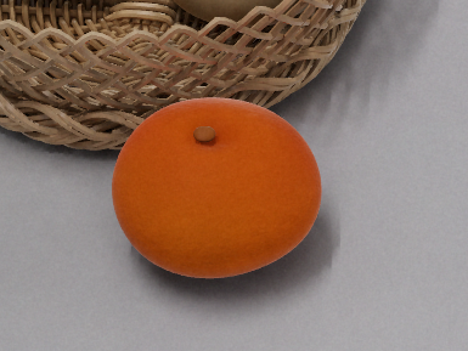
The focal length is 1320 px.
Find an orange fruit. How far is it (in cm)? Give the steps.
Pixel: (168, 190)
Edges: (112, 187), (321, 187)
Size in the image = 321 - 112 = 209 px
Physical size ≈ 7.6 cm
Distance from the camera = focal length · physical size / size in the image = 1320 · 7.6 / 209 = 48.0 cm
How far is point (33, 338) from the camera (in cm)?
47.8
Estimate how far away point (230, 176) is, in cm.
45.9
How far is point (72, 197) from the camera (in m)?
0.525
